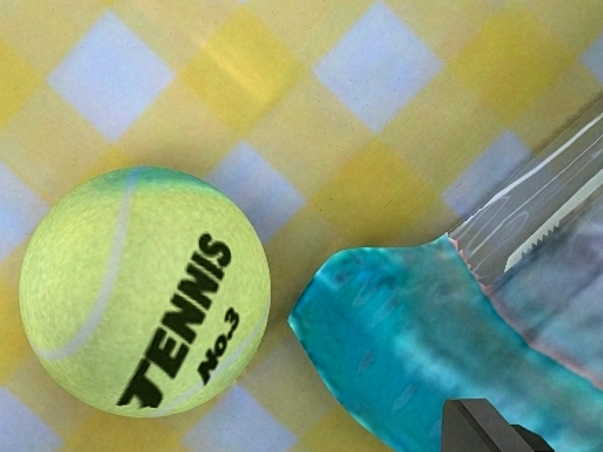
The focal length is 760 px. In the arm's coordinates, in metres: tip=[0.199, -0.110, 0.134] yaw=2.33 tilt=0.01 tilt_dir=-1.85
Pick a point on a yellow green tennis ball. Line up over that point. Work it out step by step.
Yellow green tennis ball: at (116, 309)
Spot straight below the gripper: (215, 375)
Gap right in the picture ≈ -0.022 m
Gap up in the picture ≈ 0.019 m
Picture right, in the arm's axes = (cos(yaw), sin(yaw)) = (cos(2.33), sin(2.33)) = (-0.688, 0.725)
Picture up, in the arm's axes = (-sin(yaw), cos(yaw)) = (-0.725, -0.688)
Move = gap right × picture right + gap up × picture up = -0.022 × (-0.688, 0.725) + 0.019 × (-0.725, -0.688) = (0.001, -0.029) m
Target = tip + move = (0.199, -0.110) + (0.001, -0.029) = (0.200, -0.139) m
Length of the move = √(0.001² + (-0.029)²) = 0.029 m
Lined up already (within 0.02 m)? 0.029 ≥ 0.02, so no
